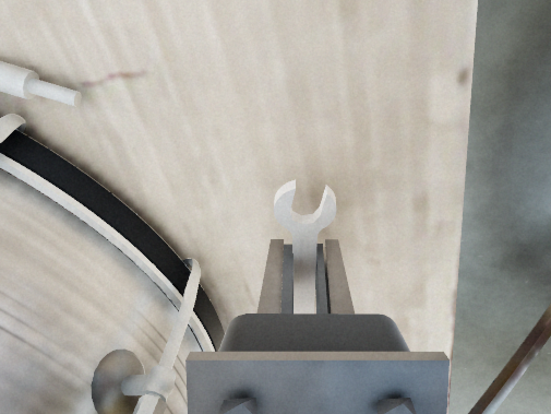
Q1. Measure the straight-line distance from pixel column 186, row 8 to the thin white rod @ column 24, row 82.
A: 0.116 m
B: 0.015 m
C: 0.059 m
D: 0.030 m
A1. C: 0.059 m

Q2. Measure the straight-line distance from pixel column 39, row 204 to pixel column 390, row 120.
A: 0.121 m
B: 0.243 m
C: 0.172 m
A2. A: 0.121 m

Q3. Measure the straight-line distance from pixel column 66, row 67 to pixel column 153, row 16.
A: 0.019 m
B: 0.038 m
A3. B: 0.038 m

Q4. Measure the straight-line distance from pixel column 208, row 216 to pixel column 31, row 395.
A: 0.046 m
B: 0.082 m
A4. B: 0.082 m

